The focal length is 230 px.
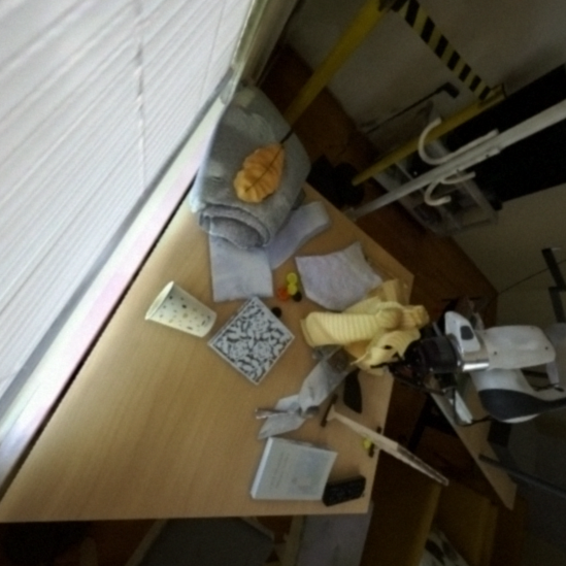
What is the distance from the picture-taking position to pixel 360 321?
0.536 m

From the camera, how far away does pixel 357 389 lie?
73.3 cm

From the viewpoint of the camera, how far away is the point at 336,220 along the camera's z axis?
79.7 cm

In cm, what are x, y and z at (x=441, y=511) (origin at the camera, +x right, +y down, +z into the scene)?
(103.1, 147.9, 136.8)

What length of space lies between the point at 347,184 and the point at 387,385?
5.103ft

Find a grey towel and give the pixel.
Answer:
[256, 223]

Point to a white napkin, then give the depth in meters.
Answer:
(253, 273), 0.618 meters

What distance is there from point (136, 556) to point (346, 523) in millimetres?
804

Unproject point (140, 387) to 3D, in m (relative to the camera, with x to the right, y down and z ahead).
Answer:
(-0.279, 0.209, 0.482)

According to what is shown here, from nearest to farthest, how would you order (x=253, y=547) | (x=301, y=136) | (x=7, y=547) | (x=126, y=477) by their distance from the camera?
(x=126, y=477) < (x=253, y=547) < (x=7, y=547) < (x=301, y=136)

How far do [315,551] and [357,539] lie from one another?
250 mm

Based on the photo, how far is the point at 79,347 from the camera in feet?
1.555

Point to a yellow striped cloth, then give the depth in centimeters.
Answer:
(392,311), 52.5 centimeters

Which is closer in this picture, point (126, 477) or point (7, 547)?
point (126, 477)

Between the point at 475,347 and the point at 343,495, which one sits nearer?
the point at 475,347

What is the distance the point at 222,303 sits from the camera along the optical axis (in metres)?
0.578

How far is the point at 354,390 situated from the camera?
72.0 cm

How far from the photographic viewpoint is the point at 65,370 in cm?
46.0

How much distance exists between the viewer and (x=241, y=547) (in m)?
0.767

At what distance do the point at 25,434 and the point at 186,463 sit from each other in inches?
10.84
